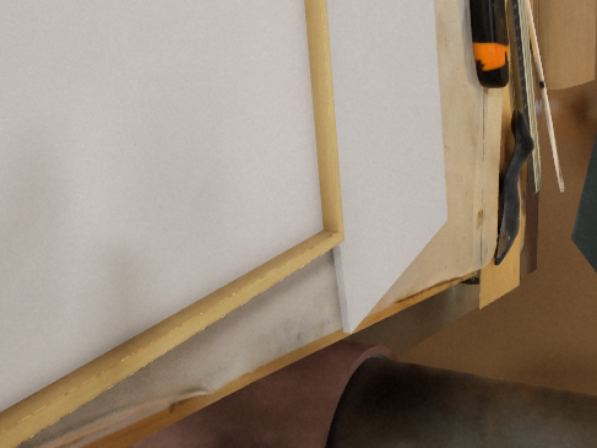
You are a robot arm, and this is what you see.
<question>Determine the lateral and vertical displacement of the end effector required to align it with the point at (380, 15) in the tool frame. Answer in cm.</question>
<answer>right 6.4 centimeters, then down 5.4 centimeters</answer>
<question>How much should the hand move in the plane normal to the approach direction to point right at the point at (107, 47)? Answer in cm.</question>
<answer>left 4.0 centimeters, then down 1.5 centimeters</answer>
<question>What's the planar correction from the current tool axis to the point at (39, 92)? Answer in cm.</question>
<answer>left 5.2 centimeters, then down 1.9 centimeters</answer>
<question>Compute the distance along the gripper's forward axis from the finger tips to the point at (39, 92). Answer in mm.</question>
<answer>80 millimeters</answer>
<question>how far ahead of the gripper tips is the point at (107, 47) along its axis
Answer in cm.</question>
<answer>10.2 centimeters</answer>
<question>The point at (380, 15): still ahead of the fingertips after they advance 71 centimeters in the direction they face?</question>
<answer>no</answer>
